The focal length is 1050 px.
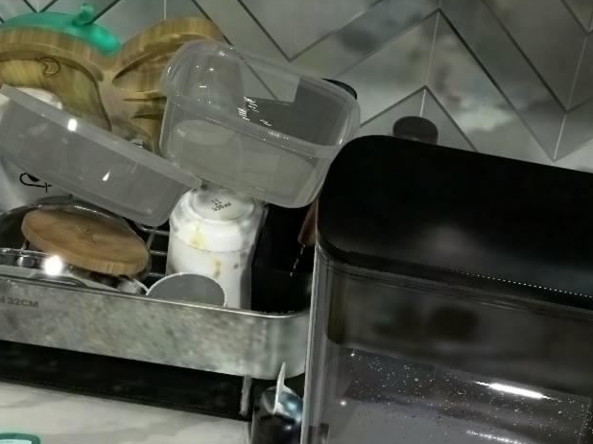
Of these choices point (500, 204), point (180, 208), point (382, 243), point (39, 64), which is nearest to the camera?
point (382, 243)

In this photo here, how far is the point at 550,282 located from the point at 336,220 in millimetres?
132

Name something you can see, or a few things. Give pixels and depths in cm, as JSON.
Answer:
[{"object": "clear plastic container", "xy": [274, 107], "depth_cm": 87.1}]

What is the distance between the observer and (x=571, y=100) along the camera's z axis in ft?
3.60

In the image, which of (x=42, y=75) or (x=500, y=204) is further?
(x=42, y=75)

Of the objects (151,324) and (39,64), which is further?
(39,64)

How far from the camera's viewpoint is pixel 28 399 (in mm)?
855

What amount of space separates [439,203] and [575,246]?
87mm

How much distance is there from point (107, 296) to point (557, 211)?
1.071 feet

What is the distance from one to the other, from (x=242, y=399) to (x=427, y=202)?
245 mm

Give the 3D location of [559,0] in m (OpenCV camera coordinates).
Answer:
(0.257, -0.217, 1.041)

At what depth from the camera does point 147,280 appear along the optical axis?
98.2 centimetres

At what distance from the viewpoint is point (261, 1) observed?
111.7 cm

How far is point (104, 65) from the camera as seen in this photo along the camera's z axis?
3.018 feet

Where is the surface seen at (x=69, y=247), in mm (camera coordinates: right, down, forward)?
(-163, 19, 751)

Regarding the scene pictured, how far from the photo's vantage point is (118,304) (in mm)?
777

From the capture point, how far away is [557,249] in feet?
2.11

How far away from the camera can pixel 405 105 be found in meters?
1.15
